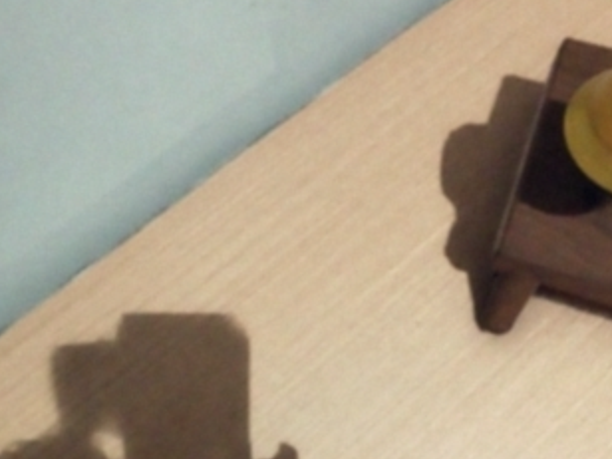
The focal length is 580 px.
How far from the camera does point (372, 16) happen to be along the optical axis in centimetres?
26.4

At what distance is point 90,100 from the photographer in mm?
188

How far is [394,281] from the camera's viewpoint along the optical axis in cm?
23.1

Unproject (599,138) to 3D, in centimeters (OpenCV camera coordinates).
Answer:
(7.6, -2.2, 15.5)

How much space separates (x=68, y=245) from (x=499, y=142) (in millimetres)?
184

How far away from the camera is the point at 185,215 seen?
0.820 ft

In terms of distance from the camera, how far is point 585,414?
0.668 ft

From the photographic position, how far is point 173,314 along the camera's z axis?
0.755 ft

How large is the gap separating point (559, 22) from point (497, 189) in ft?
0.305

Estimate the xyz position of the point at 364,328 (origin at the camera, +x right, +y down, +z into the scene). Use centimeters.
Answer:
(2.3, 4.0, 22.3)

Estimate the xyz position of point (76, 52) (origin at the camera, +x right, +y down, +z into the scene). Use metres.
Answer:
(-0.066, -0.048, 0.173)

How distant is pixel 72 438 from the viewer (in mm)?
210

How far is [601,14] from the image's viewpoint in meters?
0.283

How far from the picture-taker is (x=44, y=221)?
20.9 cm
